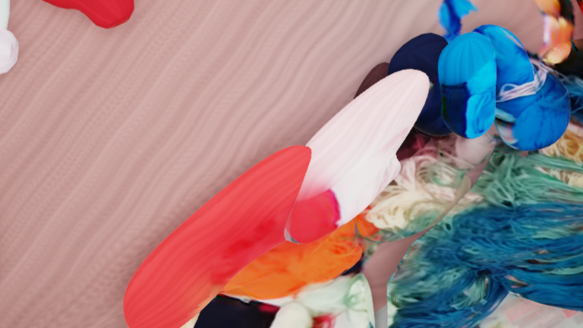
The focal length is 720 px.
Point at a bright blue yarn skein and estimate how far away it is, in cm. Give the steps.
Position in the image: (466, 74)
Opposite edges: (439, 85), (495, 85)
Size in the image = 495 − 439 = 56 px
Physical size ≈ 5.8 cm
Distance from the camera = focal length × physical size ÷ size in the image = 720 × 5.8 ÷ 56 = 74.6 cm
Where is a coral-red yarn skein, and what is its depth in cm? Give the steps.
Position in the image: (178, 276)
Opposite edges: (125, 321), (306, 171)
Size in the image = √((306 − 125)² + (321 − 171)²) = 235 px
Physical size ≈ 25.8 cm
Distance from the camera = focal length × physical size ÷ size in the image = 720 × 25.8 ÷ 235 = 79.0 cm
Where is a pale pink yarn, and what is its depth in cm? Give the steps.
Position in the image: (387, 117)
Opposite edges: (285, 226), (429, 82)
Size in the image = √((429 − 285)² + (226 − 82)²) = 204 px
Physical size ≈ 21.4 cm
Distance from the camera = focal length × physical size ÷ size in the image = 720 × 21.4 ÷ 204 = 75.5 cm
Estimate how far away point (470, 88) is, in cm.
75.0
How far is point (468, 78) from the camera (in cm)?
74.4
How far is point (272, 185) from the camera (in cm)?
73.4
